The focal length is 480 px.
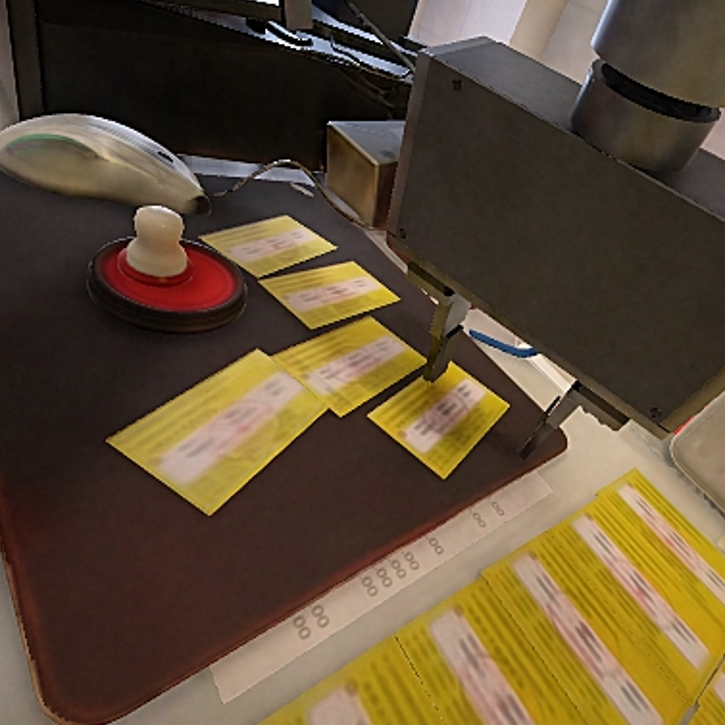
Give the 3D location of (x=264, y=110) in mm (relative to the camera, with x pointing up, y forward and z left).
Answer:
(217, 430, 77)

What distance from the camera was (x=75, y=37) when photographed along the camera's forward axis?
344mm

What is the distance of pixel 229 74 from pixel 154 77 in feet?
0.18

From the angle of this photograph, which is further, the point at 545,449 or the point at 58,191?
the point at 58,191

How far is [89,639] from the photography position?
160 millimetres

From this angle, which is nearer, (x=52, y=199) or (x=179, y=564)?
(x=179, y=564)

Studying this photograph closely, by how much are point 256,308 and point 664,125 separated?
237 mm

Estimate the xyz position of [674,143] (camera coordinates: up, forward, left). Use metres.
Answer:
(0.064, 0.129, -0.092)

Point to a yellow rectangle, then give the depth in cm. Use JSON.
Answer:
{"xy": [454, 418], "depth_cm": 28.2}

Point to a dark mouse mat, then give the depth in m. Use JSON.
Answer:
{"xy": [89, 525], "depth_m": 0.186}

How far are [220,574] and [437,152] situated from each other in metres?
0.18

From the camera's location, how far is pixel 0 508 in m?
0.18

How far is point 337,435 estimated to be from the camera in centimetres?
24.9

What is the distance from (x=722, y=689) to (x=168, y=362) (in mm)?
304

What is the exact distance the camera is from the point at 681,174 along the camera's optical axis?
5.40 inches

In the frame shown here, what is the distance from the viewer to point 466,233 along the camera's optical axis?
192mm

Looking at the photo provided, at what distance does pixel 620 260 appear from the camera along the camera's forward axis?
15.0 cm

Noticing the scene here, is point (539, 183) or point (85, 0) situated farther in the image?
point (85, 0)

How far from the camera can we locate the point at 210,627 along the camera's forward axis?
0.17 m
